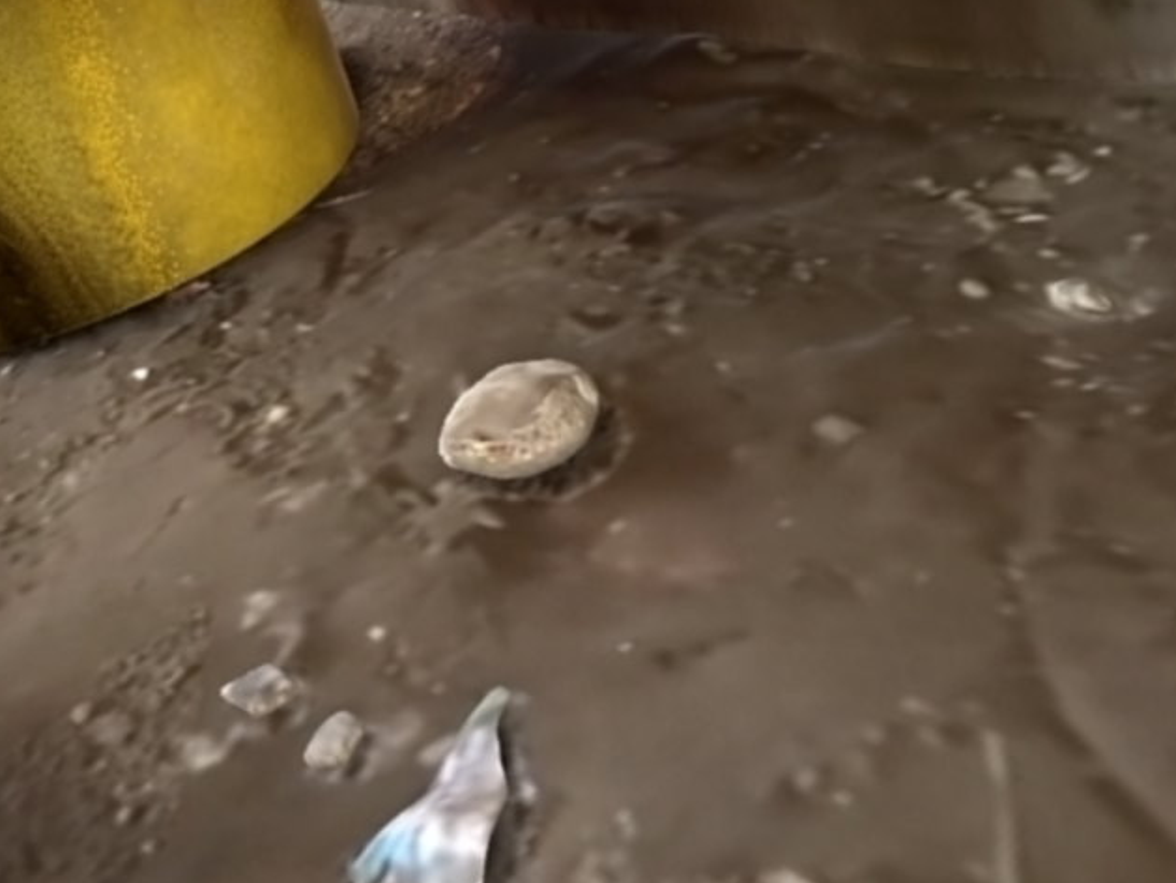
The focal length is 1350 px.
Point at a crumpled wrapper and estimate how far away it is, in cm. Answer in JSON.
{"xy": [408, 863], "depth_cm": 25.8}
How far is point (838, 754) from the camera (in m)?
0.26
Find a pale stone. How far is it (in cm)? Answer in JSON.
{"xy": [516, 405], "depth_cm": 35.8}
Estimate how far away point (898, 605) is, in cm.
30.3
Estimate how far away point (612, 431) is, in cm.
37.5
